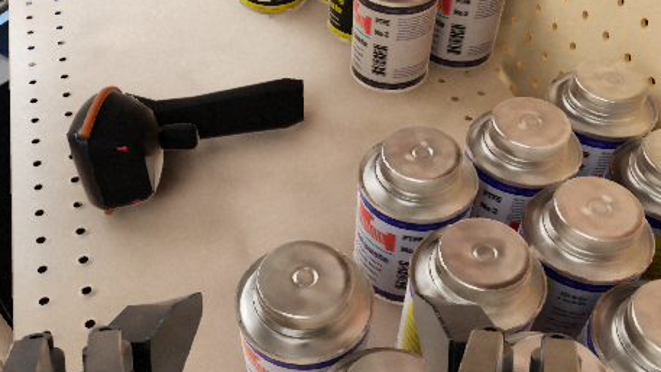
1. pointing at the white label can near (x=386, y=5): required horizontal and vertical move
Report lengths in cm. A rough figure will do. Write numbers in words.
Right by five centimetres; up by thirteen centimetres.
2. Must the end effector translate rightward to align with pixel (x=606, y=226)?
Yes.
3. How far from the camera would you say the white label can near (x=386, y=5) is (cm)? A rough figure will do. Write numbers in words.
Forty-seven centimetres.
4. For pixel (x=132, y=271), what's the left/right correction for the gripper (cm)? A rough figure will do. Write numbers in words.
Left by twelve centimetres.
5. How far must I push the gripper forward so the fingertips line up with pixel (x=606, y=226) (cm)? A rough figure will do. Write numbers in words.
Eleven centimetres.
